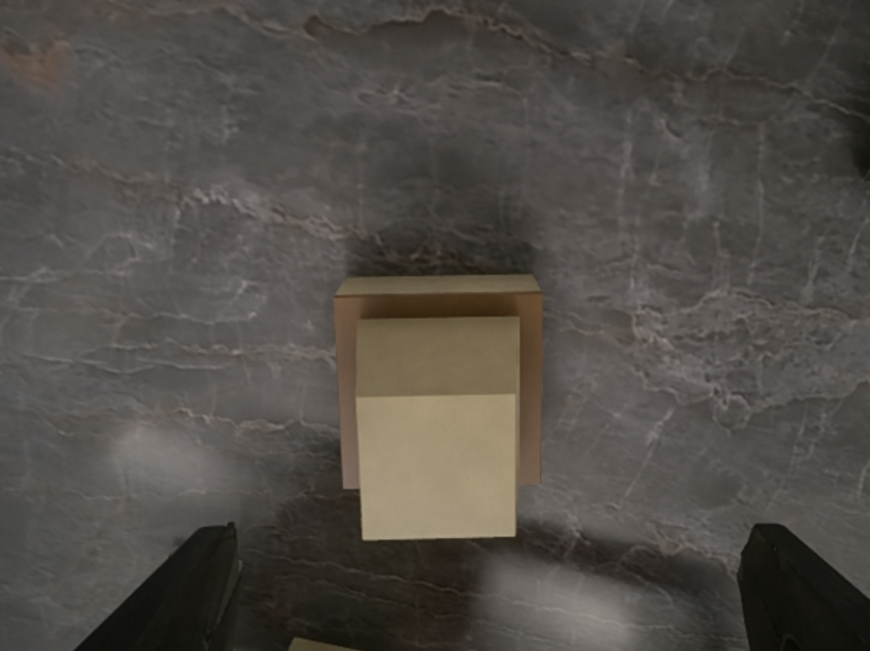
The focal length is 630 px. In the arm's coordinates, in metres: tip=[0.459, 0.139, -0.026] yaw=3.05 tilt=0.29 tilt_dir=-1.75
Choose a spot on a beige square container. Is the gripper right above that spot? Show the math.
Beige square container: at (416, 358)
Spot straight below the gripper: (483, 479)
Gap right in the picture: about -0.014 m
Gap up in the picture: about 0.020 m
Picture right, in the arm's axes = (cos(yaw), sin(yaw)) = (cos(3.05), sin(3.05)) = (-0.996, 0.091)
Picture up, in the arm's axes = (-sin(yaw), cos(yaw)) = (-0.091, -0.996)
Move = gap right * picture right + gap up * picture up = -0.014 * (-0.996, 0.091) + 0.020 * (-0.091, -0.996) = (0.012, -0.021) m
New position = tip + move = (0.459, 0.139) + (0.012, -0.021) = (0.471, 0.118) m
Length of the move = sqrt(0.012^2 + (-0.021)^2) = 0.024 m
Lined up (within 0.02 m)? 0.024 >= 0.02, so no
